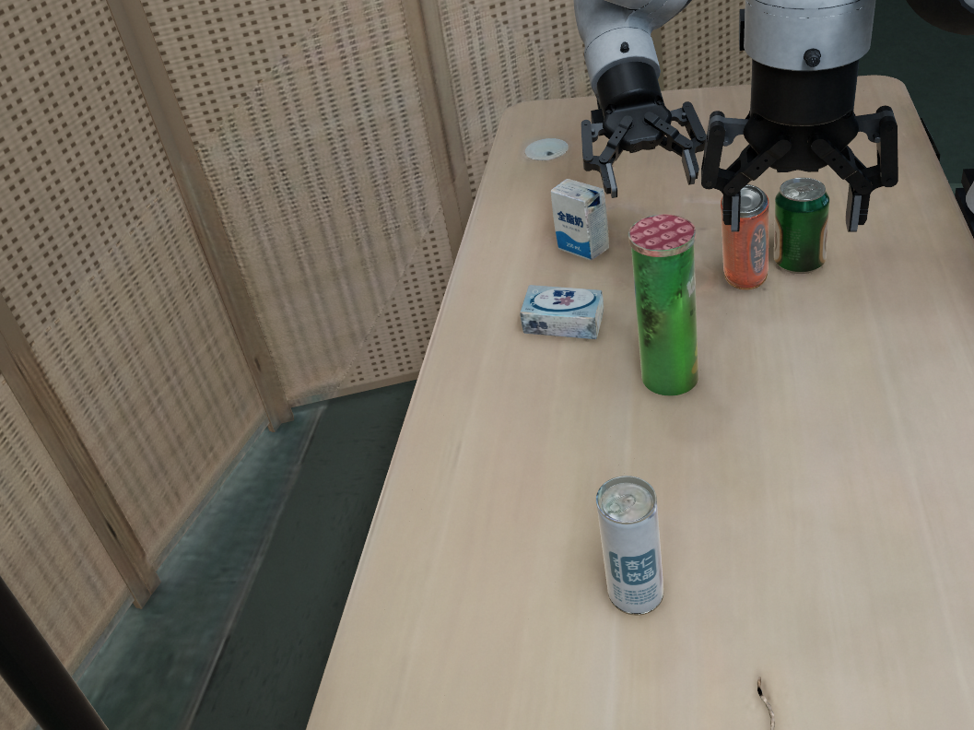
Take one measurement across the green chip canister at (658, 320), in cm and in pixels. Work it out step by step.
Physical size ≈ 6.5 cm
Edge pixels: (637, 322), (696, 319)
Size in the image = √((696 - 637)² + (322 - 319)²) = 59 px
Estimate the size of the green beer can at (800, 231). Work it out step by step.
Physical size ≈ 12.5 cm
Edge pixels: (799, 273), (803, 177)
Size in the image = √((803 - 799)² + (273 - 177)²) = 96 px
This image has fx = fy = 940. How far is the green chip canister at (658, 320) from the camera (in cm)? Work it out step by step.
Depth = focal length × physical size / size in the image = 940 × 6.5 / 59 = 103.6 cm
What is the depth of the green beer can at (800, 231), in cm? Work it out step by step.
Depth = focal length × physical size / size in the image = 940 × 12.5 / 96 = 122.4 cm
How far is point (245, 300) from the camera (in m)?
2.089
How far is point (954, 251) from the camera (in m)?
1.223
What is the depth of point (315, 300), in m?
2.124
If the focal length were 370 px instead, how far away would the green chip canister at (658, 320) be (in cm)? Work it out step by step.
Depth = focal length × physical size / size in the image = 370 × 6.5 / 59 = 40.8 cm
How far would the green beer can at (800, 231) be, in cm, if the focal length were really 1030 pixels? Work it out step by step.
Depth = focal length × physical size / size in the image = 1030 × 12.5 / 96 = 134.1 cm
